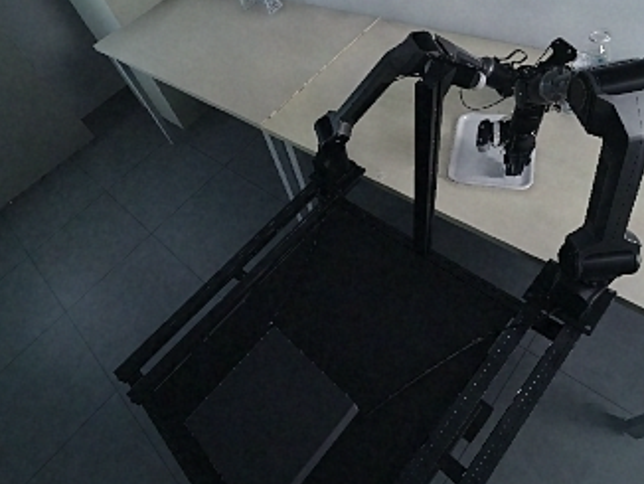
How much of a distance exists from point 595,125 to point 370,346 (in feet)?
1.846

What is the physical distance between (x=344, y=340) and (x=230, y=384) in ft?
0.862

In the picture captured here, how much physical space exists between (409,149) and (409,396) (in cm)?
66.4

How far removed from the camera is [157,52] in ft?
5.699

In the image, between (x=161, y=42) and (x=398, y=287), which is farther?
(x=161, y=42)

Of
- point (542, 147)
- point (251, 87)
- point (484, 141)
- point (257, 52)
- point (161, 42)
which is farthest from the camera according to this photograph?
point (161, 42)

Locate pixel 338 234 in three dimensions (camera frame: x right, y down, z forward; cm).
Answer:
(3.9, -2.6, 102.6)

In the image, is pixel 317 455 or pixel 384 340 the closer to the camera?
pixel 317 455

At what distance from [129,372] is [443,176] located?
938mm

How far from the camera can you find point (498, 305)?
86.3cm

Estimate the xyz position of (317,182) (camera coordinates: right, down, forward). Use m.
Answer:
(-0.019, -0.175, 1.095)

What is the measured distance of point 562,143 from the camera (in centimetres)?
104.0

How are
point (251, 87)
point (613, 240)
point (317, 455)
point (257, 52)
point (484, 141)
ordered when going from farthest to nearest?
point (257, 52), point (251, 87), point (484, 141), point (317, 455), point (613, 240)

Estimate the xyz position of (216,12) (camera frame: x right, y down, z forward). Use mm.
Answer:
(-541, -1170, 1830)

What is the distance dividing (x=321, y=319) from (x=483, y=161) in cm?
59.9

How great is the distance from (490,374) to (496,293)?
0.189 metres

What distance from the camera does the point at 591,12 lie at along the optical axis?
1088 mm

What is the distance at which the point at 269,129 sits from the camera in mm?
1288

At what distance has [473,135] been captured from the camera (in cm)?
110.3

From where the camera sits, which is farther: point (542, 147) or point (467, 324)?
point (542, 147)

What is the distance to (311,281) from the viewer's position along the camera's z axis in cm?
96.8

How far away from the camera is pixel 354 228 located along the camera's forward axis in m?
1.027

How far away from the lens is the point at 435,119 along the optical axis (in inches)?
23.89
